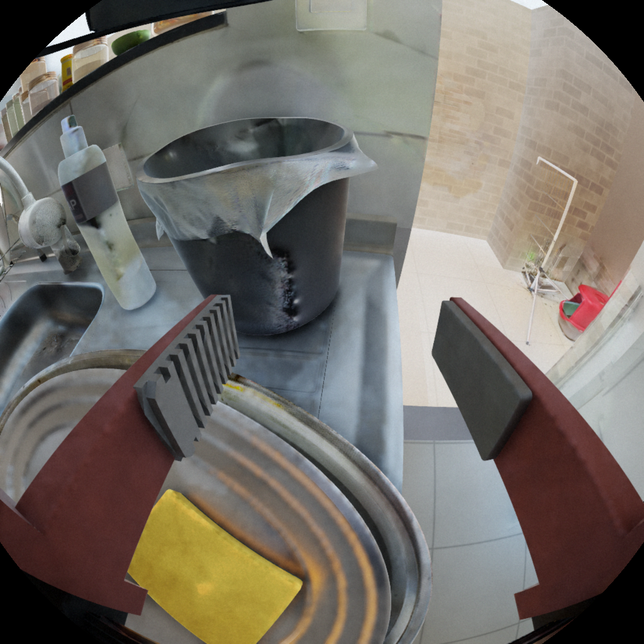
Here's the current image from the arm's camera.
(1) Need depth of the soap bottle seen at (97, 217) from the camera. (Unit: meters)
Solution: I'd estimate 0.20 meters.
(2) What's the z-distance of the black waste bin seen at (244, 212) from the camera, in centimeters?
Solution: 15 centimeters, roughly.
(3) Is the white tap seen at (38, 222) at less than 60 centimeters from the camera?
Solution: Yes
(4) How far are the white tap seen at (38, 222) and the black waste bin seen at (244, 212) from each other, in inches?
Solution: Just about 19 inches.
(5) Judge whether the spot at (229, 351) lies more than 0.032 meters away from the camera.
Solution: Yes
